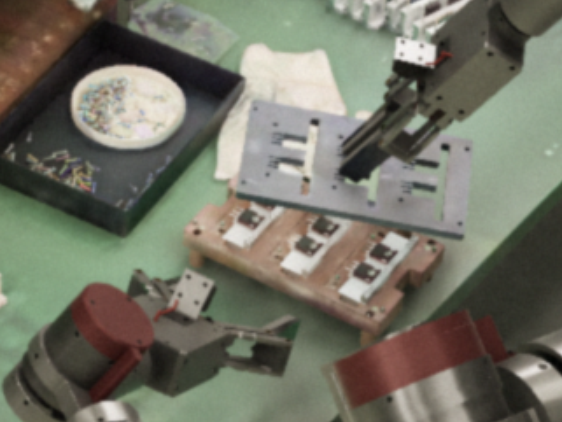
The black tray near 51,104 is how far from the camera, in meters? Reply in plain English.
Somewhere near 2.96m.

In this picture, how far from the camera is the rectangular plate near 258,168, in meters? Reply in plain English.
Roughly 2.75m.

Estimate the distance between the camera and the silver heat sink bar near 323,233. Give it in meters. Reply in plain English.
I'd estimate 2.80m.

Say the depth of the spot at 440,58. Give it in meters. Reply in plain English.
Estimated at 2.66m.

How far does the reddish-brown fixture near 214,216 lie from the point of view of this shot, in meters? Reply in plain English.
Maybe 2.81m.

